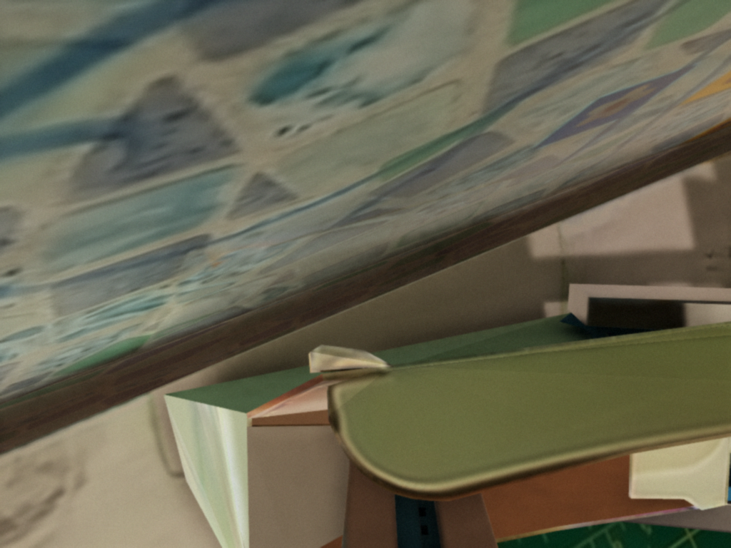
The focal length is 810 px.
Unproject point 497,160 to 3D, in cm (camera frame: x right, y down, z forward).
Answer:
(2.3, -2.0, 14.1)

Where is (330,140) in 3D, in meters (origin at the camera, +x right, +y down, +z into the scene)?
(-0.004, -0.014, 0.086)

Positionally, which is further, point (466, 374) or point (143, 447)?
point (143, 447)

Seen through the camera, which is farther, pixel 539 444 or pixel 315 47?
pixel 539 444

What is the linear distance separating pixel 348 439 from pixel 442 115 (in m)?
0.039

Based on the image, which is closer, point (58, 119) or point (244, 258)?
point (58, 119)

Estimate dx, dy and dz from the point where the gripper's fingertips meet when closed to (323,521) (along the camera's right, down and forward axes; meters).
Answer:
(-0.013, 0.002, -0.001)

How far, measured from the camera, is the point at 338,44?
0.062 m

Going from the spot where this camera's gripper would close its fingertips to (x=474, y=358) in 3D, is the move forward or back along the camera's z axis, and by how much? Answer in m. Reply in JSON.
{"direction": "back", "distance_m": 0.028}

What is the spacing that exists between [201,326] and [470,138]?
0.314 ft

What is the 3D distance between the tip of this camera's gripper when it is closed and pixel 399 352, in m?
0.051

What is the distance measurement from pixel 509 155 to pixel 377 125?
0.188 feet

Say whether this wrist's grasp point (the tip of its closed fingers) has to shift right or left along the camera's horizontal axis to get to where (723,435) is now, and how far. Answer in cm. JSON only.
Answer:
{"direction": "right", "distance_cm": 3.5}

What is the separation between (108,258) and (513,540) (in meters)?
0.129

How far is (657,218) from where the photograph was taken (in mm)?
230

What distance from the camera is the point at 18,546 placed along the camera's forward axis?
0.155 m

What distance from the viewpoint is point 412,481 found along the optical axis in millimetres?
79

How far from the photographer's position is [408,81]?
0.078 m

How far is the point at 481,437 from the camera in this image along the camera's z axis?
3.37 inches

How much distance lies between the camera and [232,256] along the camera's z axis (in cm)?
12.4

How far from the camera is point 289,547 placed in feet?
0.398

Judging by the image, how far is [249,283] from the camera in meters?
0.156

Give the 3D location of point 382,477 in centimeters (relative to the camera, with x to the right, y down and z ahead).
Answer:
(0.2, 2.0, 7.9)

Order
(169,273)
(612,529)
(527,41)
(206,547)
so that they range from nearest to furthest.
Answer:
(527,41) < (169,273) < (206,547) < (612,529)

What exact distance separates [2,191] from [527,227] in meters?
0.266

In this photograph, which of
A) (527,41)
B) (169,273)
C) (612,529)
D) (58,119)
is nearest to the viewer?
(58,119)

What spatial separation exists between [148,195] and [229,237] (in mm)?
33
